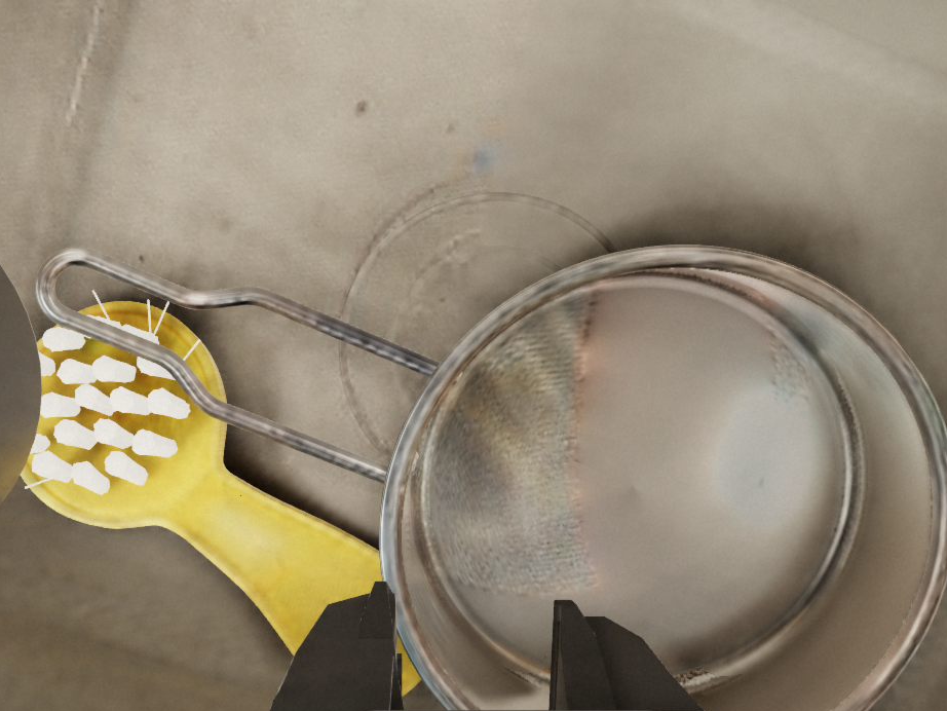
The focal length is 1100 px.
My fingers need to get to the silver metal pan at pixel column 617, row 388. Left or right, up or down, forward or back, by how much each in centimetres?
Right: 3.0 centimetres; up: 2.0 centimetres; forward: 6.0 centimetres.
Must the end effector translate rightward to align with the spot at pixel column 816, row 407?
Yes.
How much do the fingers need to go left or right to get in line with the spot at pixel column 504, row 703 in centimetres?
Right: 0.8 centimetres.
